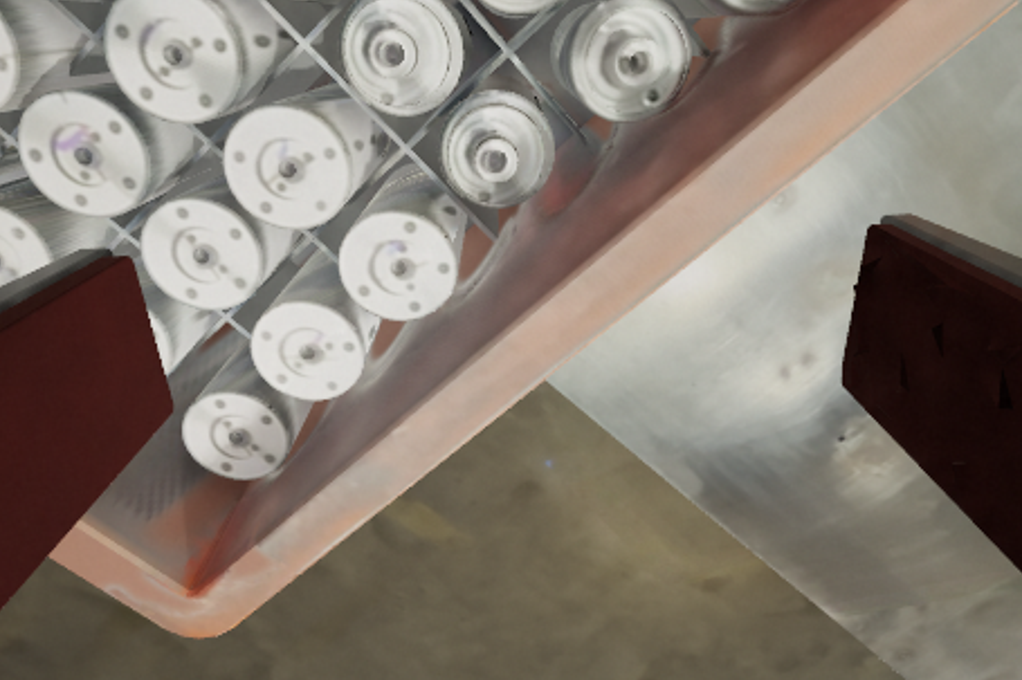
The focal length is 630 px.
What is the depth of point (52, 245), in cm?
20.4
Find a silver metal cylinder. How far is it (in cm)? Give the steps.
Location: (636, 63)
Endpoints: (577, 100), (671, 7)
Span in the image = √((671 - 577)² + (100 - 7)²) = 132 px
True span ≈ 3.9 cm
Depth = focal length × true span / span in the image = 630 × 3.9 / 132 = 18.6 cm
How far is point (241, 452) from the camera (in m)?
0.233
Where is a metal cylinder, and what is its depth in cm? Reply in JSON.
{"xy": [219, 37], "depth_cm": 17.9}
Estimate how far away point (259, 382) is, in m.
0.232
